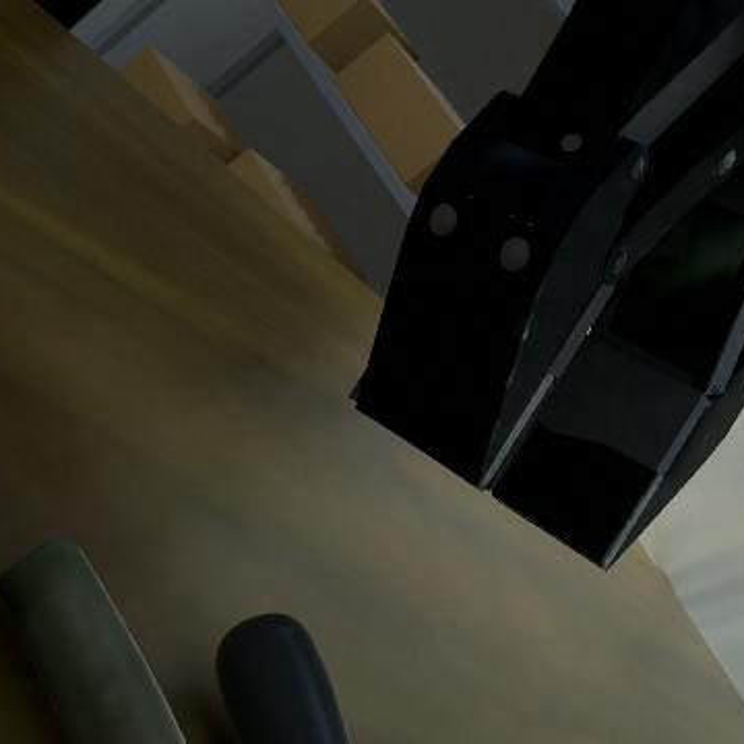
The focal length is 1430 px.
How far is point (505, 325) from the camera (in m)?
0.206
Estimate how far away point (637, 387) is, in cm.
27.2
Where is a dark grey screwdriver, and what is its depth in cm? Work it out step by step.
Location: (294, 699)
Opposite edges: (225, 705), (328, 671)
Size in pixels = √((328 − 225)² + (705 − 671)²) = 108 px
True size ≈ 2.1 cm
Depth = focal length × true size / size in pixels = 1430 × 2.1 / 108 = 27.8 cm
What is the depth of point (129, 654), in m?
0.233
